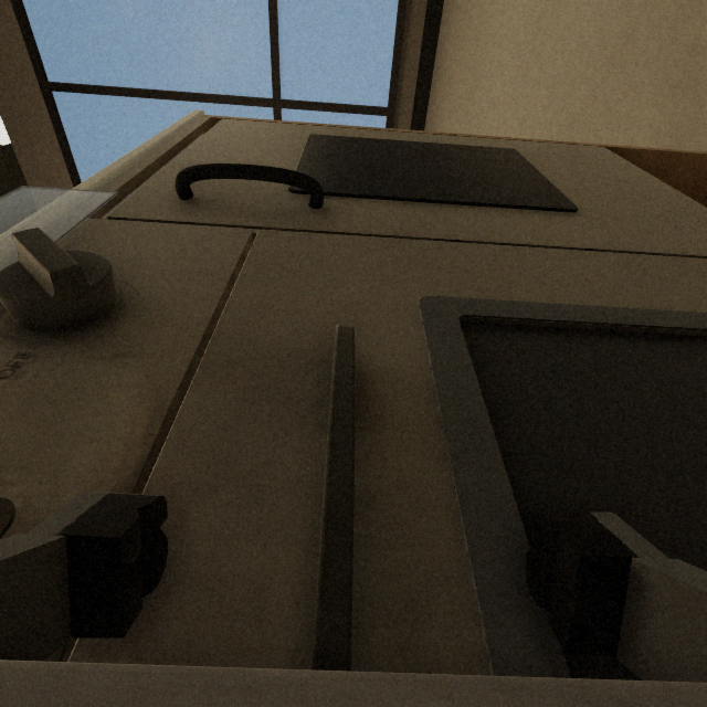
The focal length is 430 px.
Prompt: Which one is farther, camera-wise: the surface at x=283, y=357 or the appliance door at x=613, y=190?
Response: The appliance door at x=613, y=190 is more distant.

Prompt: Is the gray stove knob at x=73, y=292 out past 2 inches from the camera? Write 1 for yes and 0 for no.
Response: 1

Prompt: Pick the farther one: the surface at x=446, y=578 or the surface at x=18, y=558.
Response: The surface at x=446, y=578 is further.

Prompt: In terms of distance to the camera, which is greater: the surface at x=274, y=155 or the surface at x=584, y=254?
Response: The surface at x=274, y=155 sits farther back.

